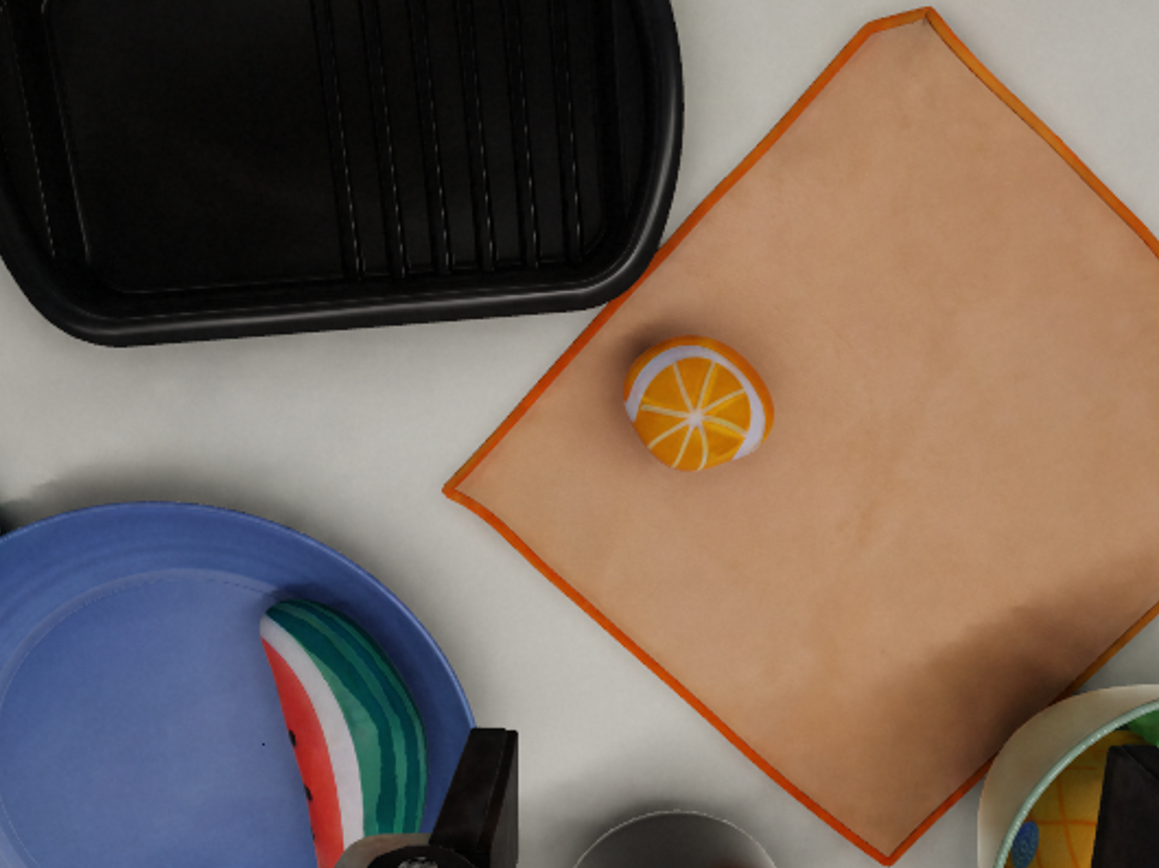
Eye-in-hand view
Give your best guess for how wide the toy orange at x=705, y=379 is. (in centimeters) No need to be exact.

About 5 cm across.

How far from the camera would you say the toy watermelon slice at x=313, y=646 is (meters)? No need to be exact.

The depth is 0.40 m.

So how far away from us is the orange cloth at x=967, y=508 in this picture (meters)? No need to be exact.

It's 0.45 m away.

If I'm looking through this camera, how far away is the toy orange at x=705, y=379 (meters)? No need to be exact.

That's 0.38 m.

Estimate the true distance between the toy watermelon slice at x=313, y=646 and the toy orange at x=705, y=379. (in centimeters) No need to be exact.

roughly 18 cm

